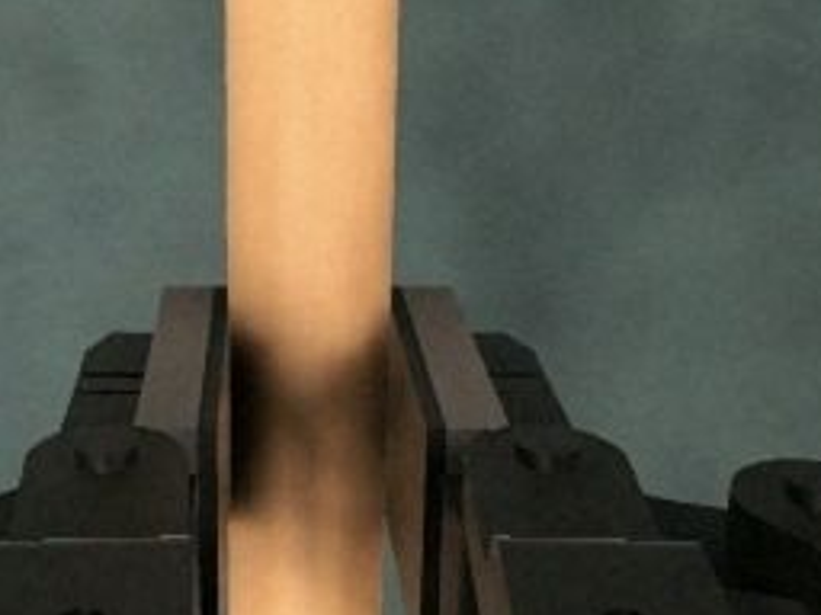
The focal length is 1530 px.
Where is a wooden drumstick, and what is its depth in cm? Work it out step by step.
Position in the image: (325, 17)
Edges: (227, 180), (393, 180)
Apparent size = 393 - 227 = 166 px
True size ≈ 1.5 cm
Distance from the camera = focal length × true size / apparent size = 1530 × 1.5 / 166 = 13.8 cm
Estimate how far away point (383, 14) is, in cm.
13.5
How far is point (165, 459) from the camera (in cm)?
11.2
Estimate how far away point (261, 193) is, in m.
0.138
